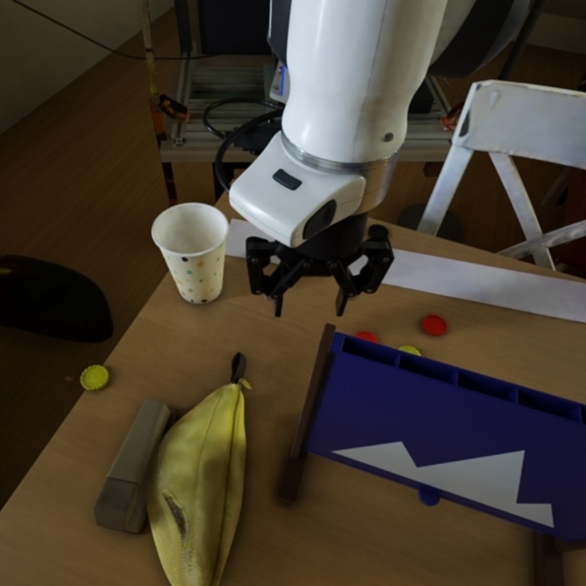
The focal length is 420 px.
[request] I need to know: is the blue gameboard at (431,441) over 0.5 m from the camera? Return a boolean.
[reply] False
[request] ok so pixel (49,544) and pixel (528,475), which one is further away from the camera in this shot
[reply] Pixel (49,544).
[request] Tell me if the yellow disc at (95,374) is beyond 0.85 m from the camera. Return a boolean.
[reply] False
[request] is pixel (224,59) further away than 0.45 m from cam
Return a boolean.
[reply] True
[request] Compute the depth of the white paper cup at (188,258) in camera coordinates. Give it in meters. Round it.
[reply] 0.49 m.
[request] how much deeper in the frame is the yellow banana shaped pouch at (199,483) than pixel (332,206)
Give it in meters. Round it.
[reply] 0.09 m.
